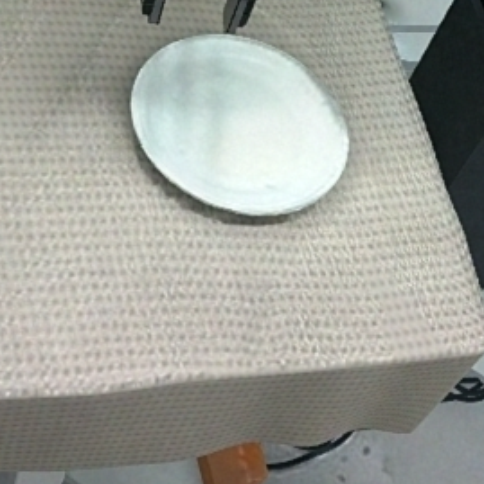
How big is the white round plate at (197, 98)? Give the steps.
Physical size ≈ 17.9 cm
Edges: (138, 74), (341, 176)
Size in the image = √((341 - 138)² + (176 - 74)²) = 227 px
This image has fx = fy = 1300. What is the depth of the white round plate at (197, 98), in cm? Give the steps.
Distance from the camera = focal length × physical size / size in the image = 1300 × 17.9 / 227 = 102.5 cm
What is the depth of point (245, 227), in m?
1.01
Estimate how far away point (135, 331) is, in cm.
93.0
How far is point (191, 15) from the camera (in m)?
1.11
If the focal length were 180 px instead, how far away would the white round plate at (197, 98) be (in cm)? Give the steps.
Distance from the camera = focal length × physical size / size in the image = 180 × 17.9 / 227 = 14.2 cm
